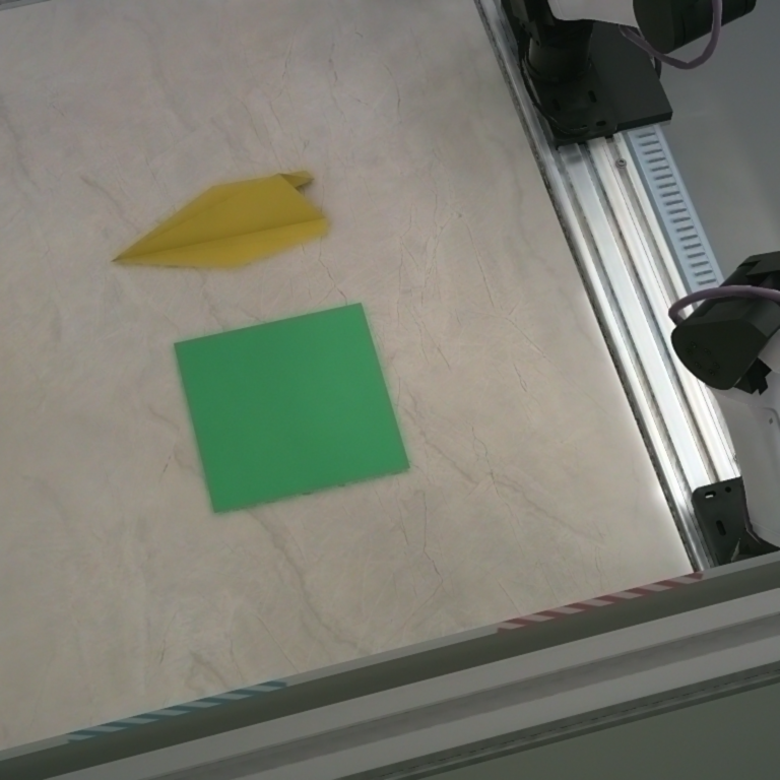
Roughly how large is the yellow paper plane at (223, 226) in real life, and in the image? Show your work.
True size ≈ 19.2 cm
Endpoints: (124, 263), (304, 197)
Apparent size = √((304 − 124)² + (263 − 197)²) = 192 px
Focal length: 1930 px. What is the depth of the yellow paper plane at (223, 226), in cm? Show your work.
Depth = focal length × true size / apparent size = 1930 × 19.2 / 192 = 193.0 cm
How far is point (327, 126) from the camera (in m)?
2.025
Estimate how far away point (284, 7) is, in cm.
210.0
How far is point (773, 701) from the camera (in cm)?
95.6
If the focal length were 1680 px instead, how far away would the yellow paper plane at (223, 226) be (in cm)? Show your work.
Depth = focal length × true size / apparent size = 1680 × 19.2 / 192 = 168.0 cm
